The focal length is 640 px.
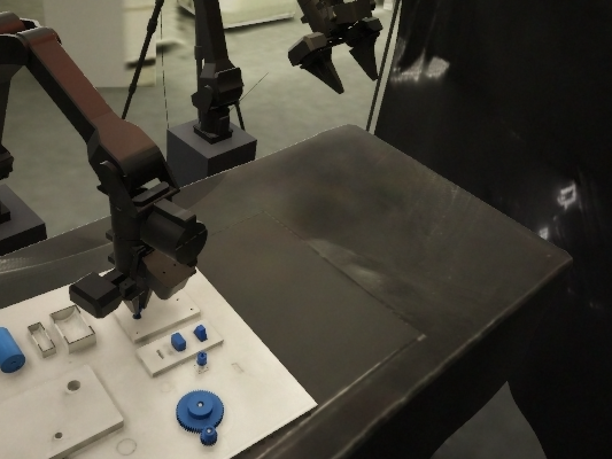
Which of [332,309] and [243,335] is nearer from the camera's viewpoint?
[243,335]

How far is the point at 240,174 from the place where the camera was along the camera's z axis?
1.296m

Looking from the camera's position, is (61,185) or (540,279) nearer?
(540,279)

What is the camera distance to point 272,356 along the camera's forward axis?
936 mm

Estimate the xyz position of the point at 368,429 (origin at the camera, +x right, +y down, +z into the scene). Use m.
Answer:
(0.085, 0.274, 0.867)

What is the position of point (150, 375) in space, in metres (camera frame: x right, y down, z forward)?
(-0.214, 0.202, 0.879)

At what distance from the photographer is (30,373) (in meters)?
0.854

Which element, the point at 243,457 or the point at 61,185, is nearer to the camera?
the point at 243,457

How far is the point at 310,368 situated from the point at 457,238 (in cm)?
45.7

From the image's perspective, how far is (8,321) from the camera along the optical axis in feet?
3.001

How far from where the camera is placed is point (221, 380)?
89.0 cm

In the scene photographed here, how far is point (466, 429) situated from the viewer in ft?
5.877

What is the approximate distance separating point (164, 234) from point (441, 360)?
18.85 inches

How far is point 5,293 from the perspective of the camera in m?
0.963

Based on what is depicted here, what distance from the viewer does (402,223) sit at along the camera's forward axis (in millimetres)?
1247

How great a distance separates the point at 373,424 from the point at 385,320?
20.2 cm

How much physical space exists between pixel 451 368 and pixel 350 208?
401 mm
